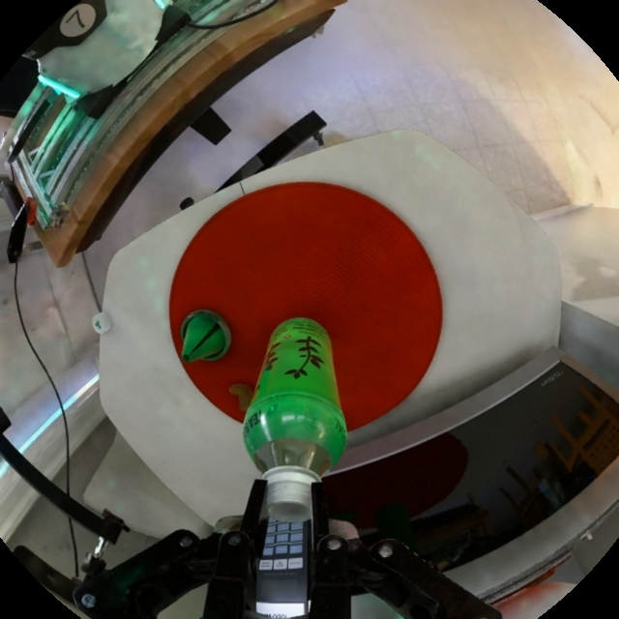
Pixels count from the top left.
the green bottle seen at (x=301, y=397) distance to camera: 14.8 cm
closer to camera (the spot at pixel (x=339, y=523) vs the green cone seen at (x=202, y=334)): the spot at pixel (x=339, y=523)
closer to viewer the spot at pixel (x=30, y=235) vs the spot at pixel (x=262, y=567): the spot at pixel (x=262, y=567)
3D dist the green bottle seen at (x=301, y=397) to the spot at pixel (x=30, y=235): 133.5 cm
depth reading for the spot at pixel (x=270, y=357): 21.5 cm
the spot at pixel (x=270, y=364) camera depth: 20.0 cm
the green cone seen at (x=202, y=334) to the spot at pixel (x=339, y=523) straight line: 26.3 cm
